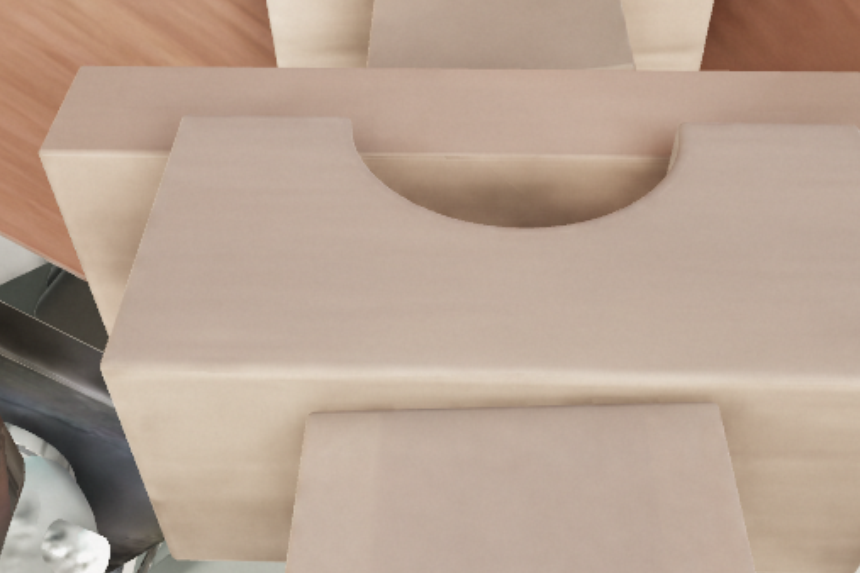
The separation between the fingertips and the point at 5,570 measures 0.237 metres.
